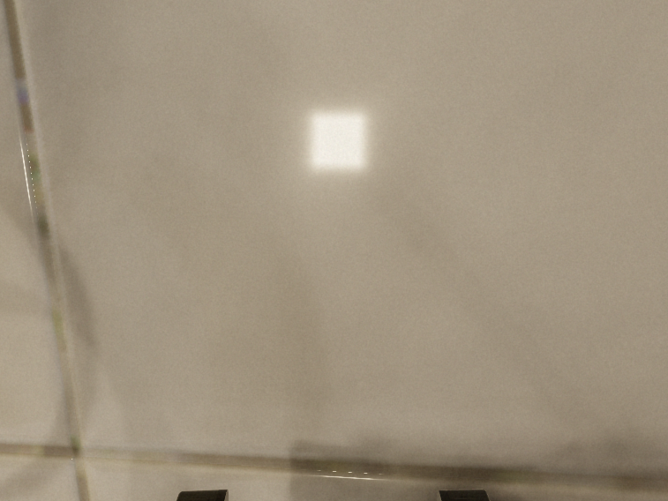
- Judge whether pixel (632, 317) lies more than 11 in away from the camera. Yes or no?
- No
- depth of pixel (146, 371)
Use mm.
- Around 147 mm
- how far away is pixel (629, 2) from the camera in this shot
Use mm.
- Around 110 mm
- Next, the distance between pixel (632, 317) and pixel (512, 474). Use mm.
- Around 30 mm
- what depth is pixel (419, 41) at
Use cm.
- Around 12.0 cm
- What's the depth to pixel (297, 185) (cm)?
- Around 13.1 cm
